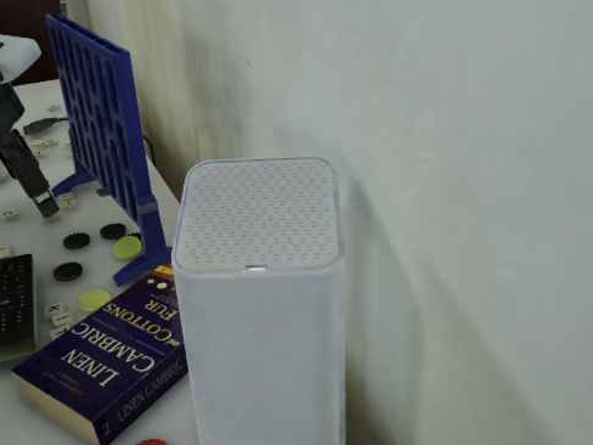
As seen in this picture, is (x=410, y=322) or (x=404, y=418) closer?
(x=410, y=322)

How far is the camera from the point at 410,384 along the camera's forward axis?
0.437 meters

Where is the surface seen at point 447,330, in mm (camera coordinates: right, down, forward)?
(90, 64, 373)

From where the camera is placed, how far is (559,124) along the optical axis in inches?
10.06

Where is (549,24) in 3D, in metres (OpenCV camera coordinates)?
(0.101, -0.079, 0.248)

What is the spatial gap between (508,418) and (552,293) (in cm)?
9.0

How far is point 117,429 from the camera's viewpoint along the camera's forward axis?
486 mm

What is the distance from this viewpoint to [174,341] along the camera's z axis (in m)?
0.542

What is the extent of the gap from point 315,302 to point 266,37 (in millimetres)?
284

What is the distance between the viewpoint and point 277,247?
1.196ft

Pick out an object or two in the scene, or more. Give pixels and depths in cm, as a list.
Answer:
- paperback book [65,381]: 50.2 cm
- black remote control [15,300]: 60.2 cm
- white router [286,367]: 38.5 cm
- yellow disc [94,303]: 63.1 cm

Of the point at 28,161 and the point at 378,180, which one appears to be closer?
the point at 378,180

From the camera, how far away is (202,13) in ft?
2.398

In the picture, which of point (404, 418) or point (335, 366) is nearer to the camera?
point (335, 366)

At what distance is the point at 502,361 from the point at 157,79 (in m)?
0.944

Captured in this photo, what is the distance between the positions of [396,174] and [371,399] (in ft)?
0.697

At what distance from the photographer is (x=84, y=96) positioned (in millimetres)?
706

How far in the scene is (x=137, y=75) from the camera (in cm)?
135.9
